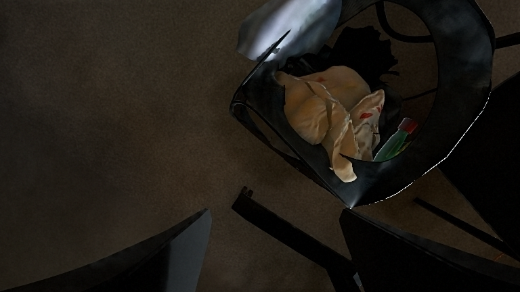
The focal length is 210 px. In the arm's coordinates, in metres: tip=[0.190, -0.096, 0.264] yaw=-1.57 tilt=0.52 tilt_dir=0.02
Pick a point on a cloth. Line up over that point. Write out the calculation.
Cloth: pixel (257, 26)
Where the gripper would land: (265, 141)
Offset right in the picture ≈ -0.015 m
Offset up in the picture ≈ 0.180 m
Picture right, in the arm's axes = (cos(yaw), sin(yaw)) = (cos(-1.57), sin(-1.57)) = (0.001, -1.000)
Picture up, in the arm's axes = (-sin(yaw), cos(yaw)) = (1.000, 0.001)
Move = offset right × picture right + offset up × picture up = -0.015 × (0.001, -1.000) + 0.180 × (1.000, 0.001) = (0.180, 0.015) m
New position = tip + move = (0.190, -0.096) + (0.180, 0.015) = (0.370, -0.081) m
Distance to move = √(0.180² + 0.015²) = 0.181 m
Lined up to begin with (within 0.02 m)? 0.181 ≥ 0.02, so no
